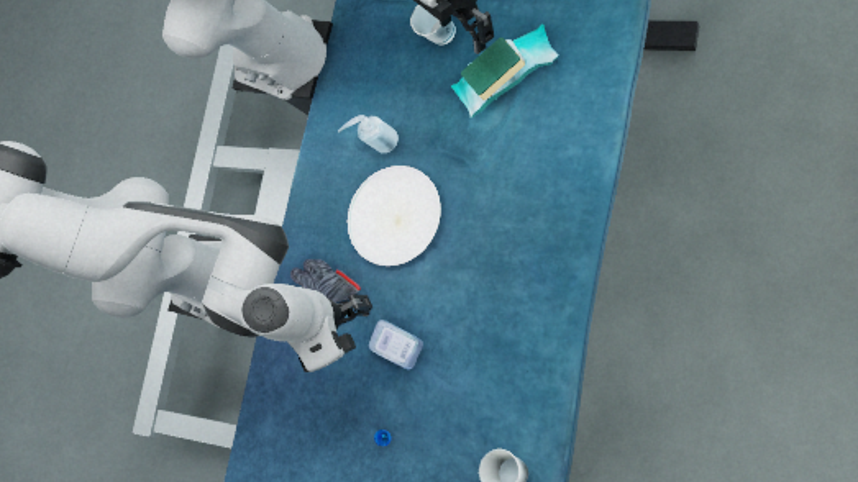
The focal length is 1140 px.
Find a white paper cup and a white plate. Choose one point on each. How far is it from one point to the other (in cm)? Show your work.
White paper cup: pixel (511, 472), depth ≈ 200.8 cm
White plate: pixel (404, 230), depth ≈ 221.9 cm
Gap in the image plane ≈ 46.7 cm
Depth gap = 221.9 - 200.8 = 21.1 cm
Total distance = √(gap in the image plane² + depth gap²) = √(46.7² + 21.1²) = 51.2 cm
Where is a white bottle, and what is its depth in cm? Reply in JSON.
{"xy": [378, 141], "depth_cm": 222.6}
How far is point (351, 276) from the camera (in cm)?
224.9
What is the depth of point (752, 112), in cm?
272.0
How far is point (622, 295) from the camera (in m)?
2.749
